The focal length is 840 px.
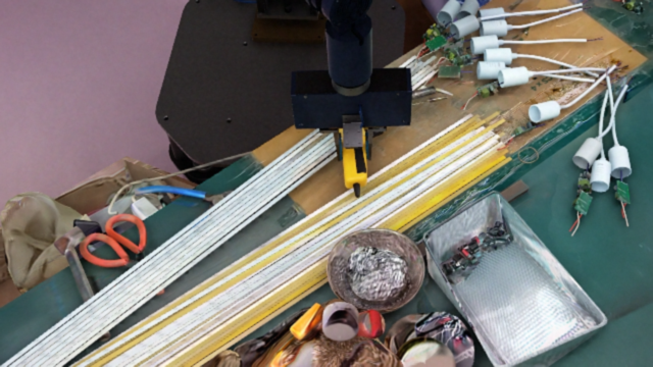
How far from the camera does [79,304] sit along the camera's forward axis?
1.17 metres

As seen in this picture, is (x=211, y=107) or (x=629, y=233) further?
(x=211, y=107)

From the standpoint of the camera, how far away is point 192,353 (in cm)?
110.7

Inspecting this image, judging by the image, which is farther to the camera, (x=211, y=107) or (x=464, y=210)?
(x=211, y=107)

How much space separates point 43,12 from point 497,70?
1.77 meters

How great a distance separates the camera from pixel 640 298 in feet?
3.69

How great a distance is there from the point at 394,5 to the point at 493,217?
93.2 cm

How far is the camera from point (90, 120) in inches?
92.84

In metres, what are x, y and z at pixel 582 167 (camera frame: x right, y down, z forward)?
(0.381, -0.024, 1.247)

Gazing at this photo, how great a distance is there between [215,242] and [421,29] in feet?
3.67

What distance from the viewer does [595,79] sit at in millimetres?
1345

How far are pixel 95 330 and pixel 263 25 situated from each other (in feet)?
3.34

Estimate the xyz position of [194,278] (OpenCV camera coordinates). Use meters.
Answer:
(-0.187, 0.135, 1.183)

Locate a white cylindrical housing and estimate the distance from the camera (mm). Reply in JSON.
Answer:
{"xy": [604, 167], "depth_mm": 1214}

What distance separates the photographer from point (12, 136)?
2.34m

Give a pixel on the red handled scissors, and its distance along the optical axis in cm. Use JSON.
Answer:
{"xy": [89, 239], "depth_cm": 121.3}

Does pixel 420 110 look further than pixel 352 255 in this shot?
Yes

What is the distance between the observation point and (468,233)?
117.7 centimetres

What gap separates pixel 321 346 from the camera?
1.05m
